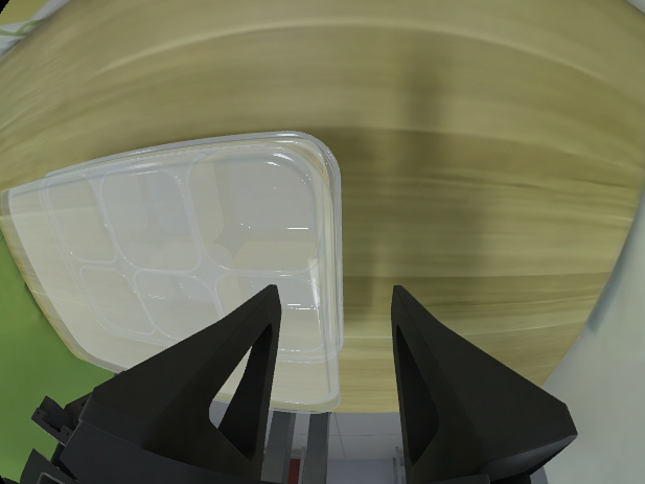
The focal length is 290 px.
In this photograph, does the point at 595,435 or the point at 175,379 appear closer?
the point at 175,379

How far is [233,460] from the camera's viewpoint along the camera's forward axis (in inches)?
2.31

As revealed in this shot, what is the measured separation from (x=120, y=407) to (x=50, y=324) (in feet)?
2.322

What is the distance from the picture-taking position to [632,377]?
6.98 inches

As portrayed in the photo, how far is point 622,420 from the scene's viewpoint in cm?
17.2

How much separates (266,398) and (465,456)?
71 millimetres

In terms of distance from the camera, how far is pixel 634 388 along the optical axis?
171mm

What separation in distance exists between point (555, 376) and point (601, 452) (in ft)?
0.573

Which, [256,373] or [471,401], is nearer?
[471,401]

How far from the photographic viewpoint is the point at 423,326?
0.222 feet

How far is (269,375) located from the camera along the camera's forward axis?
0.304ft

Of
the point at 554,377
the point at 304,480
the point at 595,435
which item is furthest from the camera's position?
the point at 304,480

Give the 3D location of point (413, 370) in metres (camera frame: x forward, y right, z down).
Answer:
(0.085, 0.029, 0.042)

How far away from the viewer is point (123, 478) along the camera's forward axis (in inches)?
1.05

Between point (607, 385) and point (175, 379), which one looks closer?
point (175, 379)

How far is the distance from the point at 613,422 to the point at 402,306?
1.433 feet

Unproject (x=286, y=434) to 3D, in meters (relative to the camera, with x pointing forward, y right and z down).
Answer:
(0.587, -0.096, 0.457)

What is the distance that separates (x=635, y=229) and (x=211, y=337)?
1.354ft

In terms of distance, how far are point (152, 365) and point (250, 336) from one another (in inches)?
1.26

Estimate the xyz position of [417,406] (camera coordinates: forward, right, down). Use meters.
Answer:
(0.078, 0.029, 0.052)

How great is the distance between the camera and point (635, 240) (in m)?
0.196

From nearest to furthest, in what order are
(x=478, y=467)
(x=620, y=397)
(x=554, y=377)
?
(x=478, y=467) → (x=620, y=397) → (x=554, y=377)

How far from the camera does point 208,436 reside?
0.164ft
